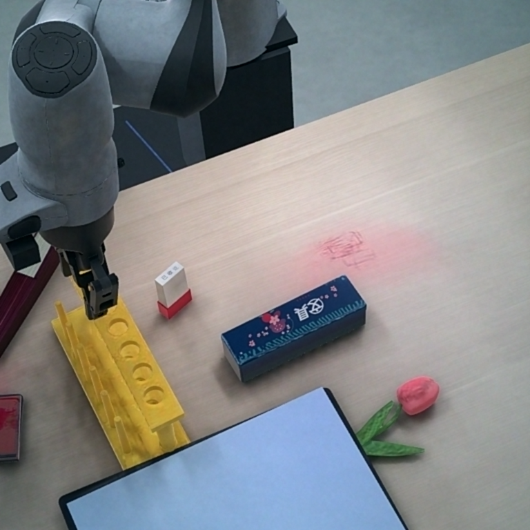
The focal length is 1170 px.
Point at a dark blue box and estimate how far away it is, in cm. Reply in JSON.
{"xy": [333, 317], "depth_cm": 129.0}
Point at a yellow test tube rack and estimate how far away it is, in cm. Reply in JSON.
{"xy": [114, 350], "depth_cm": 122.0}
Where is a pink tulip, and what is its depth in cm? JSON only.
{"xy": [422, 393], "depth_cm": 123.6}
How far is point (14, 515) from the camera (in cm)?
121.3
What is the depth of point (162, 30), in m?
1.012
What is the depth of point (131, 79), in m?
1.020
